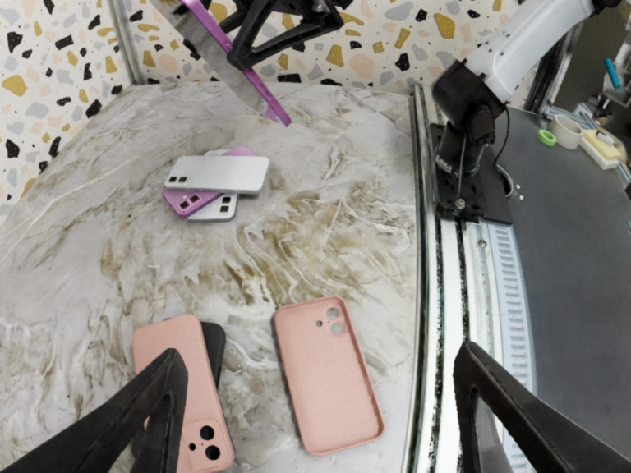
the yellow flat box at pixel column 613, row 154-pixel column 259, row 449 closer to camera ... Pixel column 259, row 449.
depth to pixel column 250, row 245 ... 38.1 cm.
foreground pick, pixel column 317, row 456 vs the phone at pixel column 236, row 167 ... Pixel column 317, row 456.
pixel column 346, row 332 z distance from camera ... 31.1 cm.
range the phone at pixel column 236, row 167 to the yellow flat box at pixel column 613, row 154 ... 78.8 cm.
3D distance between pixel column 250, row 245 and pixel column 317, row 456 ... 24.5 cm.
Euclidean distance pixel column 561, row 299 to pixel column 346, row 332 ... 28.8 cm.
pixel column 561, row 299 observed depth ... 32.8 cm.
